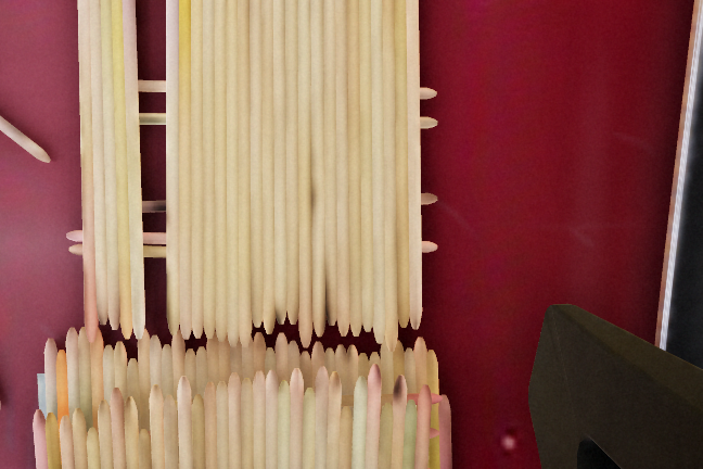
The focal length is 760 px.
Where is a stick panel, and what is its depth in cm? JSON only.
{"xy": [275, 150], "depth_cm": 11.8}
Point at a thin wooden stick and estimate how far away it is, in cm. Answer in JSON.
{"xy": [36, 151], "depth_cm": 12.0}
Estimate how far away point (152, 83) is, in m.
0.119
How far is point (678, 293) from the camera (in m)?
0.105
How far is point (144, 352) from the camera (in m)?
0.121
